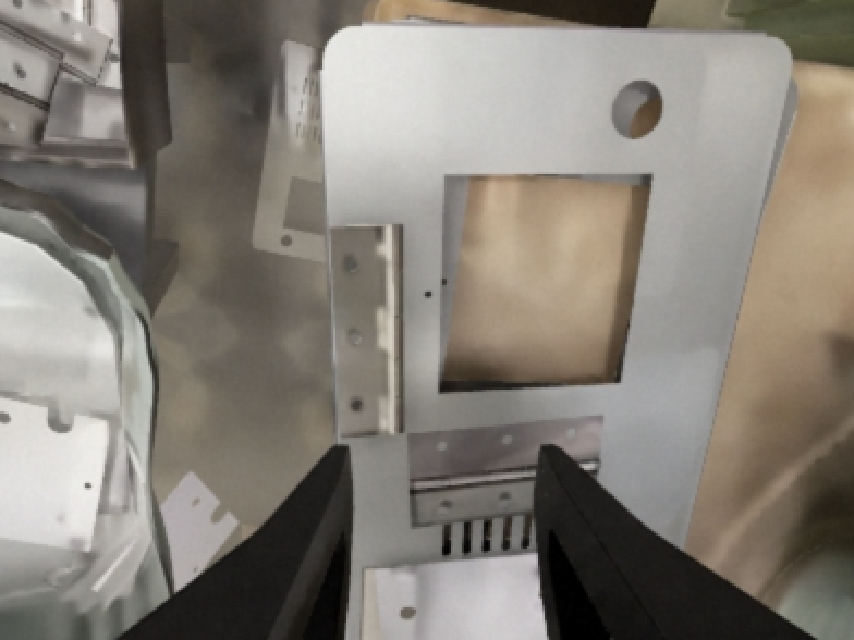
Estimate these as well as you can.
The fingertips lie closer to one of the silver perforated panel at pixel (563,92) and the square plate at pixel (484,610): the silver perforated panel.
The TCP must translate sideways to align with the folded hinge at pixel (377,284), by 17 millimetres to the left.
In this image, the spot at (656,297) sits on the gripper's right.
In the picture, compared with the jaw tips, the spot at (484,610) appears lower.
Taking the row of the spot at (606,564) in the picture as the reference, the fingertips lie above it.
